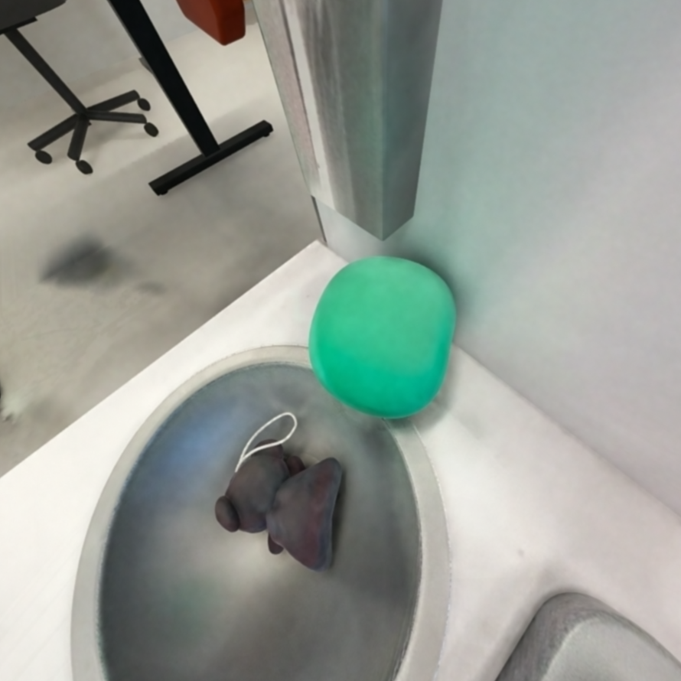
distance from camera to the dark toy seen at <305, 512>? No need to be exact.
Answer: 5 inches.
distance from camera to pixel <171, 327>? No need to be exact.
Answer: 29 inches.
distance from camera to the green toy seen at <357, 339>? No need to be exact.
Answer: 3 inches.
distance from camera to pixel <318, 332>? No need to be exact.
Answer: 4 inches.
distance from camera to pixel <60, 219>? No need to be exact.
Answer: 42 inches.
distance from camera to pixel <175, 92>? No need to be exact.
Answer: 32 inches.
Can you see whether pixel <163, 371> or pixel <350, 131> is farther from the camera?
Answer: Pixel <163, 371>.
